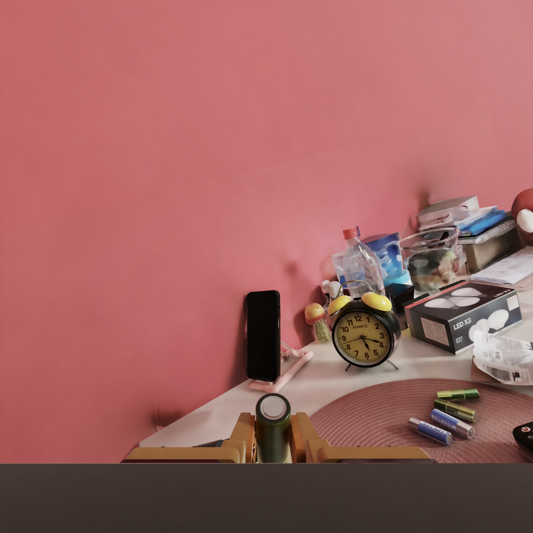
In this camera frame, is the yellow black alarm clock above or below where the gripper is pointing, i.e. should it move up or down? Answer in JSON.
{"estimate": "up"}
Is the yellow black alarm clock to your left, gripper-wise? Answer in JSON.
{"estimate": false}
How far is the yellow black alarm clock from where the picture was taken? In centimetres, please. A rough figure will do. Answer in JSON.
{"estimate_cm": 54}
